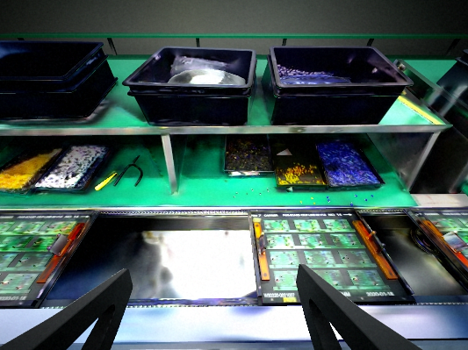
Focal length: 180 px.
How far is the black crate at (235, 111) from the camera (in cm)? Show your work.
Physical span ≈ 31.6 cm
Opposite edges: (122, 85), (257, 85)
Apparent span = 257 - 122 = 135 px
Depth = focal length × physical span / apparent span = 180 × 31.6 / 135 = 42.1 cm
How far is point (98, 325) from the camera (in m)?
0.077
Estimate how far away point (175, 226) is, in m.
0.586
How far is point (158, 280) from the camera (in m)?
0.491
